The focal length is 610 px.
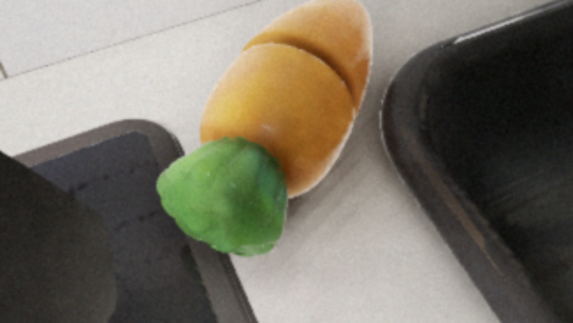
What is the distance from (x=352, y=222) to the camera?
0.538 feet

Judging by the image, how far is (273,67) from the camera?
5.81 inches

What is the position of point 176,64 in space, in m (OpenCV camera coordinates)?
(-0.035, -0.032, 0.203)

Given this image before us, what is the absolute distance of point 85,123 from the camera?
0.189 meters

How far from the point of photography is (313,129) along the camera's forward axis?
5.69 inches

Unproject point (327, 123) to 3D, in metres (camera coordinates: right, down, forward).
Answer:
(0.010, -0.009, 0.148)

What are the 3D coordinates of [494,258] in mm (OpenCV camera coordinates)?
(51, 23, 148)

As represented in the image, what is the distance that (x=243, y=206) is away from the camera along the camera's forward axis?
0.133 metres

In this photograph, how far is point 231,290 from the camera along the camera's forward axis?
15.1 cm

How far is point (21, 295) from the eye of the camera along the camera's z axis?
0.056 meters

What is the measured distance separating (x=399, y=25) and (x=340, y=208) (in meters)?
0.077

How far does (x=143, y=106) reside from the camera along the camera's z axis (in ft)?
0.631

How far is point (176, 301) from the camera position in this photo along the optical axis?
15.0 cm
